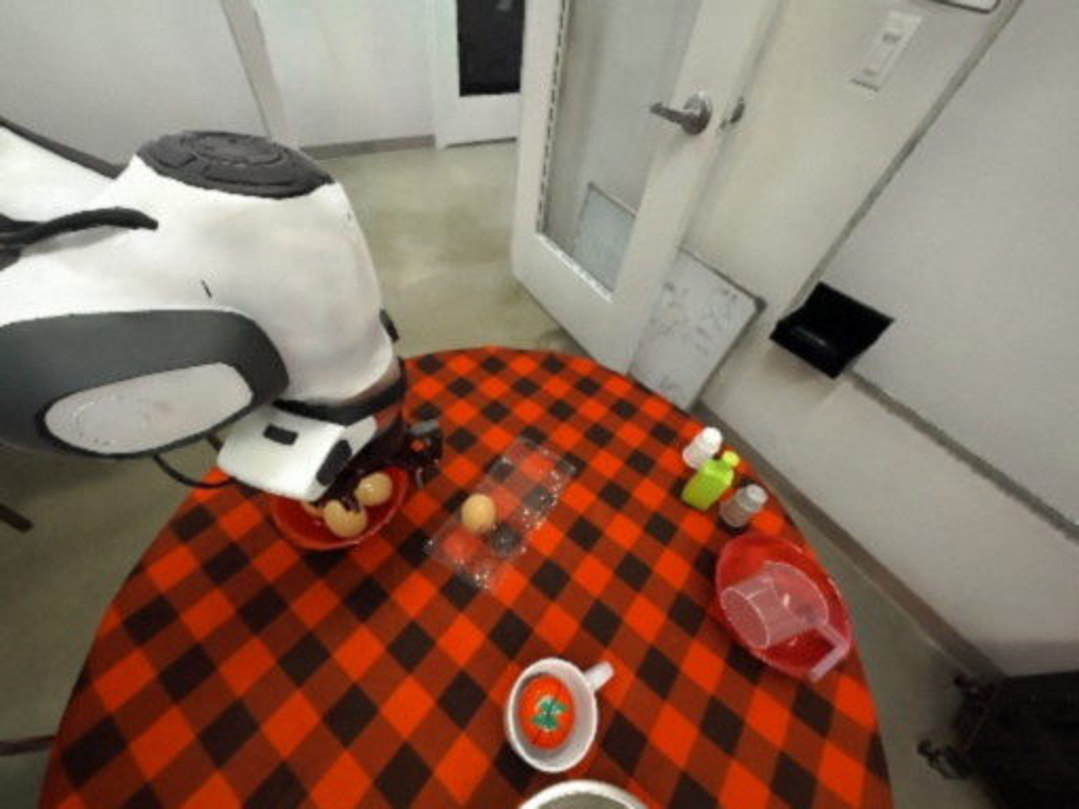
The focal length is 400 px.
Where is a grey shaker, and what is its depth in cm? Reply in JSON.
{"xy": [742, 512], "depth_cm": 57.9}
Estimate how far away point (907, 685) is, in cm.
116.1
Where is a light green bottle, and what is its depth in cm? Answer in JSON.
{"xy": [713, 477], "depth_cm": 55.7}
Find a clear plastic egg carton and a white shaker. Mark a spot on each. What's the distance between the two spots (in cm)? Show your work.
Clear plastic egg carton: pixel (485, 563), depth ≈ 52.2 cm
White shaker: pixel (698, 458), depth ≈ 64.6 cm
Offset in the image plane ≈ 34.9 cm
Depth offset = 64.6 - 52.2 = 12.4 cm
Total distance = √(offset in the image plane² + depth offset²) = √(34.9² + 12.4²) = 37.0 cm
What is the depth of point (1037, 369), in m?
0.843
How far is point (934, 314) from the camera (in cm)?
94.5
